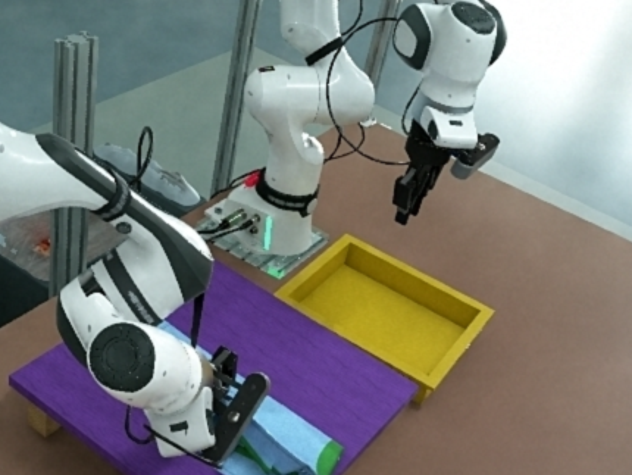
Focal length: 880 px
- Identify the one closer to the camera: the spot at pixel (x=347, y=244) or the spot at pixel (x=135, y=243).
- The spot at pixel (x=135, y=243) is in front.
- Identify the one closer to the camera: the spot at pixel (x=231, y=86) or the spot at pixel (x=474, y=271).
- The spot at pixel (x=474, y=271) is in front.
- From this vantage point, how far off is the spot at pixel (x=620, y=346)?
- The spot at pixel (x=620, y=346) sits about 1.84 meters away.
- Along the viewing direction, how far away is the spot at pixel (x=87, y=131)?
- Approximately 1.83 meters.
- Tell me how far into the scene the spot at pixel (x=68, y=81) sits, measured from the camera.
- Looks like 1.70 meters.
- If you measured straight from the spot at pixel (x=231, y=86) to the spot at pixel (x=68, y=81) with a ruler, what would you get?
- About 0.63 meters apart.
